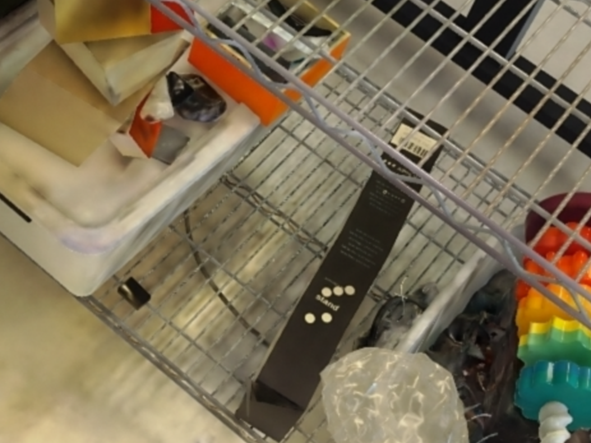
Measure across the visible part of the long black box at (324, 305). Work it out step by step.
True span ~ 6.4 cm
Edge pixels: (302, 292), (350, 321)
Span in the image = sqrt((350 - 302)**2 + (321 - 292)**2) = 56 px
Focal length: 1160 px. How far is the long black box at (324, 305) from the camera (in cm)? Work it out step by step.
Depth = focal length * true span / span in the image = 1160 * 6.4 / 56 = 132.6 cm
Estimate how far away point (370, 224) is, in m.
1.399
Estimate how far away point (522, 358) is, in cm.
127.1
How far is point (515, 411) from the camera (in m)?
1.282
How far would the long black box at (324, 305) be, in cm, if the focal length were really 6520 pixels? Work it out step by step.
Depth = focal length * true span / span in the image = 6520 * 6.4 / 56 = 745.1 cm
